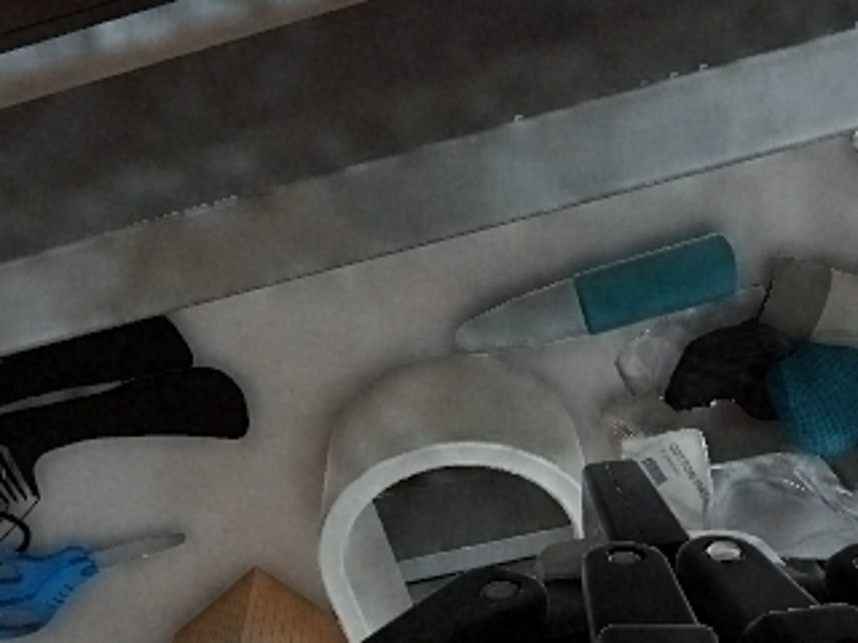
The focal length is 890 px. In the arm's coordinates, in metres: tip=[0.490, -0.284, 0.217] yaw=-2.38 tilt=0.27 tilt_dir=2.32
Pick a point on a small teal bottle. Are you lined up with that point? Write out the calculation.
Small teal bottle: pixel (599, 298)
Where the gripper would land: (499, 148)
Gap right in the image: about 0.037 m
Gap up in the image: about -0.055 m
Image right, in the arm's axes = (cos(yaw), sin(yaw)) = (cos(-2.38), sin(-2.38)) = (-0.724, -0.690)
Image up, in the arm's axes = (-sin(yaw), cos(yaw)) = (0.690, -0.724)
Move = gap right * image right + gap up * image up = 0.037 * (-0.724, -0.690) + (-0.055) * (0.690, -0.724) = (-0.065, 0.014) m
New position = tip + move = (0.490, -0.284) + (-0.065, 0.014) = (0.425, -0.270) m
Length of the move = sqrt((-0.065)^2 + 0.014^2) = 0.066 m
Lined up (within 0.02 m)? 0.066 >= 0.02, so no
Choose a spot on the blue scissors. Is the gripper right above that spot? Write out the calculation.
Blue scissors: pixel (38, 574)
Where the gripper would land: (499, 148)
Gap right in the image: about -0.234 m
Gap up in the image: about -0.201 m
Image right, in the arm's axes = (cos(yaw), sin(yaw)) = (cos(-2.38), sin(-2.38)) = (-0.724, -0.690)
Image up, in the arm's axes = (-sin(yaw), cos(yaw)) = (0.690, -0.724)
Move = gap right * image right + gap up * image up = -0.234 * (-0.724, -0.690) + (-0.201) * (0.690, -0.724) = (0.031, 0.307) m
New position = tip + move = (0.490, -0.284) + (0.031, 0.307) = (0.521, 0.023) m
Length of the move = sqrt(0.031^2 + 0.307^2) = 0.309 m
Lined up (within 0.02 m)? 0.309 >= 0.02, so no
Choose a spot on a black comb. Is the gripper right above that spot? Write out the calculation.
Black comb: pixel (229, 419)
Where the gripper would land: (499, 148)
Gap right in the image: about -0.125 m
Gap up in the image: about -0.116 m
Image right, in the arm's axes = (cos(yaw), sin(yaw)) = (cos(-2.38), sin(-2.38)) = (-0.724, -0.690)
Image up, in the arm's axes = (-sin(yaw), cos(yaw)) = (0.690, -0.724)
Move = gap right * image right + gap up * image up = -0.125 * (-0.724, -0.690) + (-0.116) * (0.690, -0.724) = (0.010, 0.170) m
New position = tip + move = (0.490, -0.284) + (0.010, 0.170) = (0.500, -0.114) m
Length of the move = sqrt(0.010^2 + 0.170^2) = 0.170 m
Lined up (within 0.02 m)? 0.170 >= 0.02, so no
